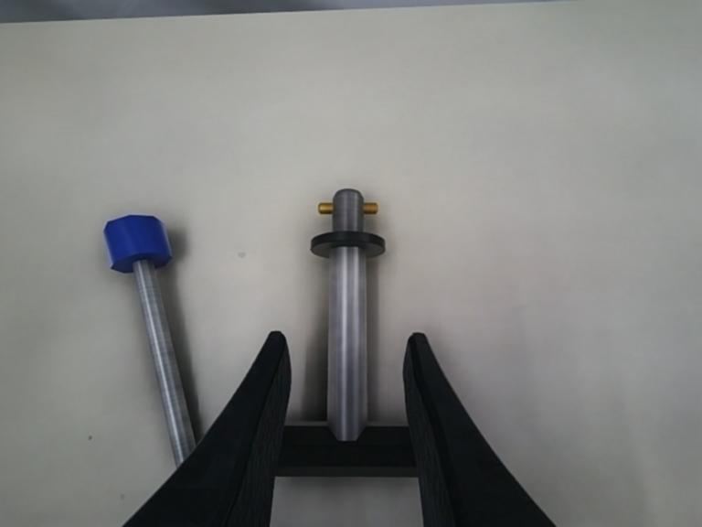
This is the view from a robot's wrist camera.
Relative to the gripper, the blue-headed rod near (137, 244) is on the left.
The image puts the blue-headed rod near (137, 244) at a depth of 0.14 m.
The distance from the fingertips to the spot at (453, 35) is 0.20 m.
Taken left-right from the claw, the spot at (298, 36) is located 0.03 m left.
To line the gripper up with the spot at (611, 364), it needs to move 0.11 m right.
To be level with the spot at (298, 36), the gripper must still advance 0.17 m.
